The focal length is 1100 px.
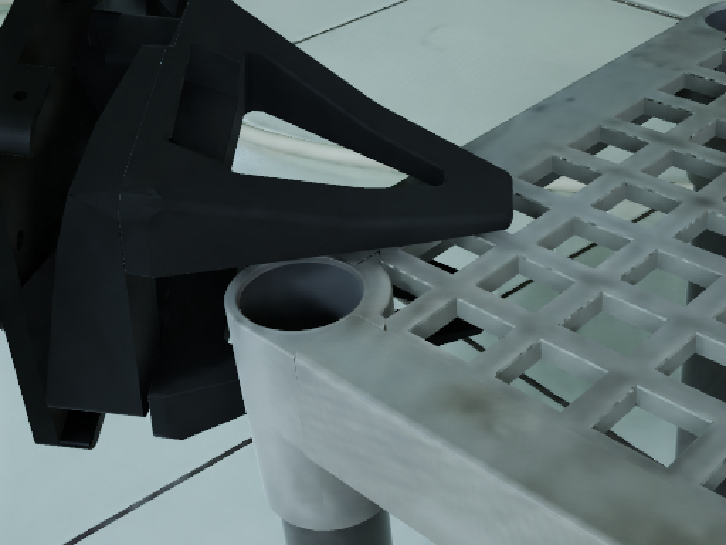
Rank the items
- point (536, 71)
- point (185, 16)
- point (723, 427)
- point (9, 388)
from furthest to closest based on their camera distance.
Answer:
1. point (536, 71)
2. point (9, 388)
3. point (185, 16)
4. point (723, 427)

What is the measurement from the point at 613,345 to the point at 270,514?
0.654 feet

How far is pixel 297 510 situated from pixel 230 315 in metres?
0.046

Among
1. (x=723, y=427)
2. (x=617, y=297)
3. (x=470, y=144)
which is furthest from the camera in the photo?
(x=470, y=144)

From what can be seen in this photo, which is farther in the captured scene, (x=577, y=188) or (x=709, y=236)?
(x=577, y=188)

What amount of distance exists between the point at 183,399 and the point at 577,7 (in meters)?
0.781

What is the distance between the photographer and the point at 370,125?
23.3cm

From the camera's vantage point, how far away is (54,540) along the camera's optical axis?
50.4cm

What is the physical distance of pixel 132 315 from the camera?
0.718 ft

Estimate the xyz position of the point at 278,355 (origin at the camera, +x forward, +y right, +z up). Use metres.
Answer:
(0.201, -0.015, -0.015)

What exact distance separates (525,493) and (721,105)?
0.140m

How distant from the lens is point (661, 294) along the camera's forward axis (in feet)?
1.972

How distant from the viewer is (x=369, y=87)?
0.860 meters

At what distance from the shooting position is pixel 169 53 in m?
0.221

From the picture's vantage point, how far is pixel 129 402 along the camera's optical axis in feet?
0.787

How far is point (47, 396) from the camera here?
0.790 ft

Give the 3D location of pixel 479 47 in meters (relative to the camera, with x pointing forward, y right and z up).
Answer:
(0.897, 0.095, 0.183)

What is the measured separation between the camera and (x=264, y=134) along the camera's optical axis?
2.555 ft

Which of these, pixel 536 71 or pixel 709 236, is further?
pixel 536 71

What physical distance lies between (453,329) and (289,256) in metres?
0.053

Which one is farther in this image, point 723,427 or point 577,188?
point 577,188

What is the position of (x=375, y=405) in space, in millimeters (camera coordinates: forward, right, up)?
(186, 2, -22)

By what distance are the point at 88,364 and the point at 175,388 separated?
0.063ft
